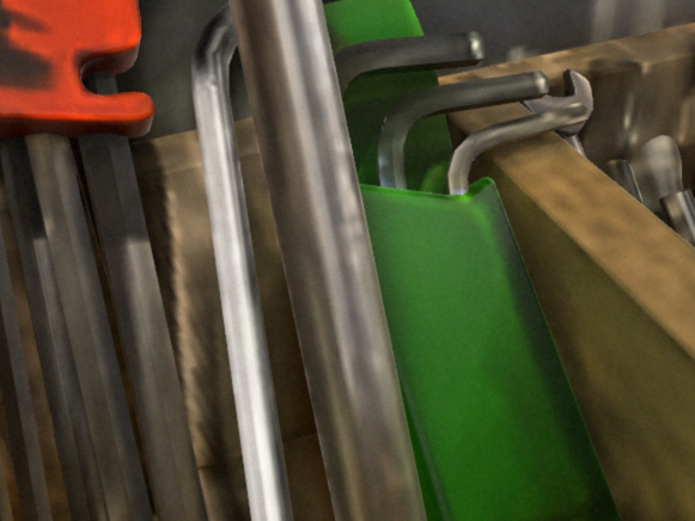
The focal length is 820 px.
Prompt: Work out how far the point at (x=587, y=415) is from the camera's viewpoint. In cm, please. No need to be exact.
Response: 14 cm.

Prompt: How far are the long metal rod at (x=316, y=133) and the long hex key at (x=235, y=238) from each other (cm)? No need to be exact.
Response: 4 cm.

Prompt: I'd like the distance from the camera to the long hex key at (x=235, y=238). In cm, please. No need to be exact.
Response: 15 cm.

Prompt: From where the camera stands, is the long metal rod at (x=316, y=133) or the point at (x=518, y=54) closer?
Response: The long metal rod at (x=316, y=133).

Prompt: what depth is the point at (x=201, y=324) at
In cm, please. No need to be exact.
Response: 18 cm.

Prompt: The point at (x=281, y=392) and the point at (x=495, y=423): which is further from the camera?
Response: The point at (x=281, y=392).

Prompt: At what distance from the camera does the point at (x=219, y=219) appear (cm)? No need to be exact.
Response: 15 cm.

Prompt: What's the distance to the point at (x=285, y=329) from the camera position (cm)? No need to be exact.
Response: 19 cm.

